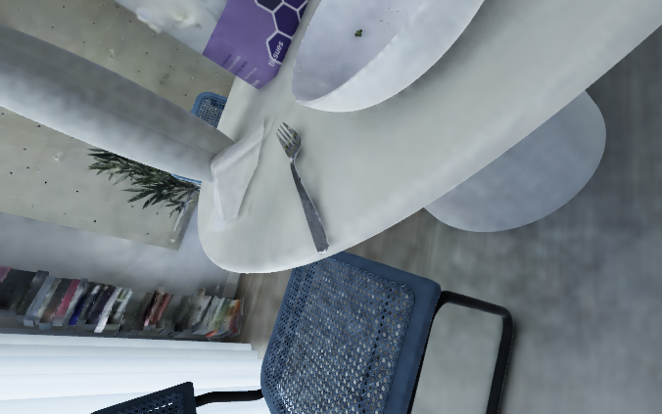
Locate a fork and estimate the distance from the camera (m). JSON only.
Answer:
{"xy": [311, 219], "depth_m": 0.218}

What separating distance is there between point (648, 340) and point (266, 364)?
34.09 inches

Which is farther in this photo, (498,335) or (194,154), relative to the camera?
(498,335)

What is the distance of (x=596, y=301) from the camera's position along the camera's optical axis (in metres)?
0.643

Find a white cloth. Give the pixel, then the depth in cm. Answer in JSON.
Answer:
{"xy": [240, 172], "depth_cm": 40.8}

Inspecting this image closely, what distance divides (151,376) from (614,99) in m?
1.866

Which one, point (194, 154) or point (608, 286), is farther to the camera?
point (608, 286)

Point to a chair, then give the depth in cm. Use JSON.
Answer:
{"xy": [431, 301], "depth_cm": 46.5}

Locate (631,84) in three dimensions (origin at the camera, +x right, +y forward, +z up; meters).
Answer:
(0.781, 0.715, 0.325)

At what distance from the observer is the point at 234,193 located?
0.403 meters

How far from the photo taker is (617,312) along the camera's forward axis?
2.019 feet

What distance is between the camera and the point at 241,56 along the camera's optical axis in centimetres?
46.4

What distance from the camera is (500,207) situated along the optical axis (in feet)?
2.396

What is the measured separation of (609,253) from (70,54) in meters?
1.155

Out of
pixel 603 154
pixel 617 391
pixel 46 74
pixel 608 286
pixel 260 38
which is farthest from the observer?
pixel 603 154

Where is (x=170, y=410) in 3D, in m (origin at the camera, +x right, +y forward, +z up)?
(-0.369, 0.596, -0.462)

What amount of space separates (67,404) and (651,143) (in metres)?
1.844

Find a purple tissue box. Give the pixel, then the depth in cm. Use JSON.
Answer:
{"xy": [264, 32], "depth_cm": 47.0}

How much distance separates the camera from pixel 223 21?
0.429 meters

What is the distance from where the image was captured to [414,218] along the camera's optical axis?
109.2 centimetres

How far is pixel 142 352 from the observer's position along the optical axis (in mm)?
1258

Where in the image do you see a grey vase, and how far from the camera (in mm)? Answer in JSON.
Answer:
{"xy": [30, 69], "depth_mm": 335}
